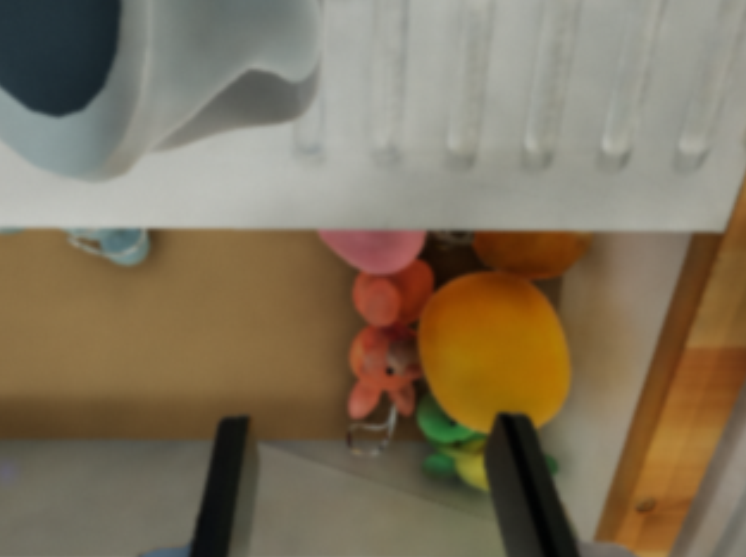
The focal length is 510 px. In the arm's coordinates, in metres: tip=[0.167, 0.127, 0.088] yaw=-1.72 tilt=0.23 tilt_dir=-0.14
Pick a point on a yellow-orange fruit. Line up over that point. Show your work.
Yellow-orange fruit: pixel (475, 360)
Where the gripper would land: (362, 269)
Offset right in the image ≈ 0.041 m
Offset up in the image ≈ -0.024 m
Image right, in the arm's axes = (cos(yaw), sin(yaw)) = (cos(-1.72), sin(-1.72)) = (-0.149, -0.989)
Image up, in the arm's axes = (-sin(yaw), cos(yaw)) = (0.989, -0.149)
Move = offset right · image right + offset up · image up = 0.041 · (-0.149, -0.989) + (-0.024) · (0.989, -0.149) = (-0.030, -0.037) m
Target = tip + move = (0.167, 0.127) + (-0.030, -0.037) = (0.137, 0.090) m
Distance to move = √((-0.030)² + (-0.037)²) = 0.048 m
Lined up to begin with (within 0.02 m)? 0.048 ≥ 0.02, so no
